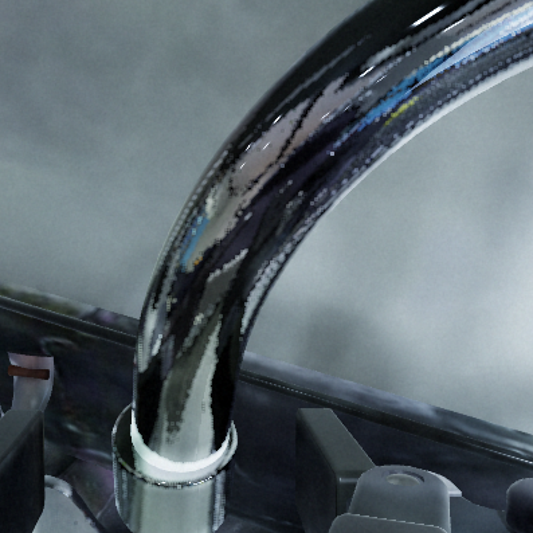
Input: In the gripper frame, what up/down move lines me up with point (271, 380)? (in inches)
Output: You'd move 0.8 inches down.
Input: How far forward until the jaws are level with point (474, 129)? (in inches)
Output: About 3.0 inches, forward only.
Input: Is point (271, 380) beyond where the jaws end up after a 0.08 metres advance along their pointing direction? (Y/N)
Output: Y.
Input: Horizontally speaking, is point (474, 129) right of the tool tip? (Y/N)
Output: Y.
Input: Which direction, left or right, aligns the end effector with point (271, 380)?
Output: right
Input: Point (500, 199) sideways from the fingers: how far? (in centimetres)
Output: It's 11.0 centimetres to the right.
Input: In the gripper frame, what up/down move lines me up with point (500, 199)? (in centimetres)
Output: Go 5.8 centimetres up.
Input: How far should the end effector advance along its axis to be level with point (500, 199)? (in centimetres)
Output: 8.4 centimetres from the fingertips.
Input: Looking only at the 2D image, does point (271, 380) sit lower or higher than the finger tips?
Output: Point (271, 380) is higher in the 2D image.
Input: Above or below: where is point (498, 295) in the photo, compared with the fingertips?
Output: Point (498, 295) appears above the fingertips in the photo.
